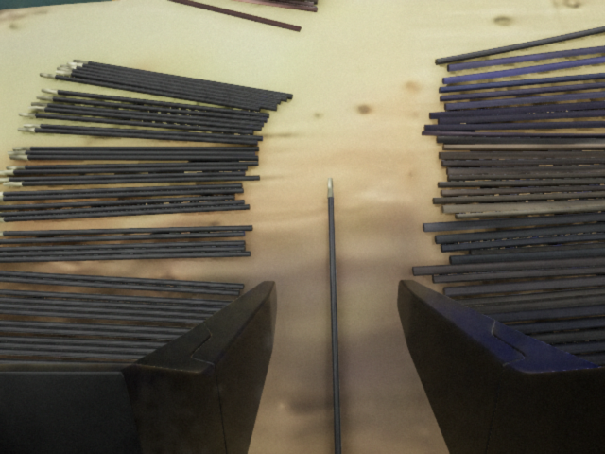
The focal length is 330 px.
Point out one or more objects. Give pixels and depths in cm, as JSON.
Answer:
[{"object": "dark rods", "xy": [535, 113], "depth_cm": 16.4}]

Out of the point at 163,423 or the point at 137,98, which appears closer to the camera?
the point at 163,423

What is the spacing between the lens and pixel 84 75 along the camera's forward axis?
0.188m

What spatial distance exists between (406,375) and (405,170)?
9.3 centimetres

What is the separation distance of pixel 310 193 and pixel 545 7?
0.177m

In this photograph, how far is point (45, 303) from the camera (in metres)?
0.149

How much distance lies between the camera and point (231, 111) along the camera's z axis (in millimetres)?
175

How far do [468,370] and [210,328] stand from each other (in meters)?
0.054

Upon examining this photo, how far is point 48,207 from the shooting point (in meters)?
0.165

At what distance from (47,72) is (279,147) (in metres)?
0.149

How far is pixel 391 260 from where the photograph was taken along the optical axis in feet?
0.490

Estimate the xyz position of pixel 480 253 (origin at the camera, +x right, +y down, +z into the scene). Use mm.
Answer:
(78, 12, 145)

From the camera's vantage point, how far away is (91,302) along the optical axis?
0.148 m

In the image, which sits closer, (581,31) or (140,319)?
(140,319)

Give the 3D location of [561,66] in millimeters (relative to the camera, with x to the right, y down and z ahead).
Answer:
(136, -84, 173)

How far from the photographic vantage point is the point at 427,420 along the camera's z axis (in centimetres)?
12.9

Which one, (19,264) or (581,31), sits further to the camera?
(581,31)

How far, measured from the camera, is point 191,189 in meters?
0.164
